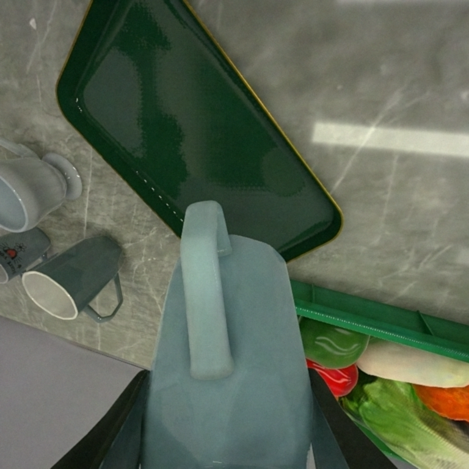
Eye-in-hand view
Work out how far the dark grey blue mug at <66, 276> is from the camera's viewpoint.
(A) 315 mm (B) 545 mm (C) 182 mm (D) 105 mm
(A) 315 mm
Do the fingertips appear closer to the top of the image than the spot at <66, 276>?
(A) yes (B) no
(B) no
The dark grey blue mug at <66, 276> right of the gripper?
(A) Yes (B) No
(B) No
